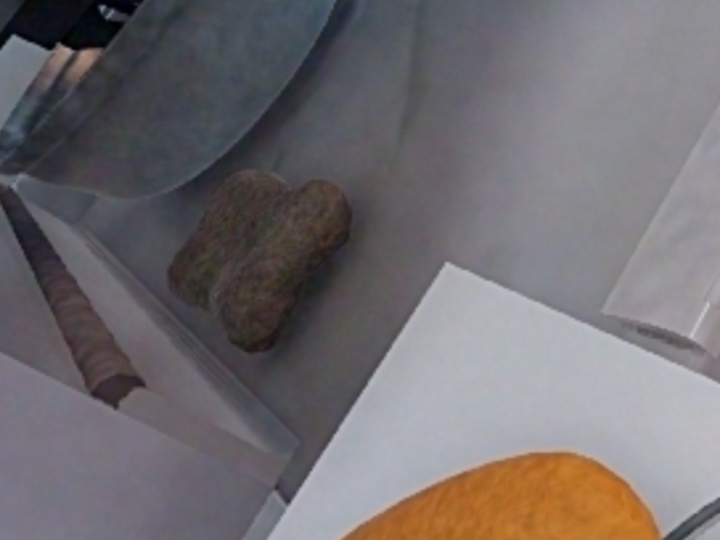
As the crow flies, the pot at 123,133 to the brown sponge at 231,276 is 135mm.
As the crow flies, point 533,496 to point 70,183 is 375mm.
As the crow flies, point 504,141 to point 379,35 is 148mm.
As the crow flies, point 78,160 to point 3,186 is 242mm.
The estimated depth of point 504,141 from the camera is 241mm.
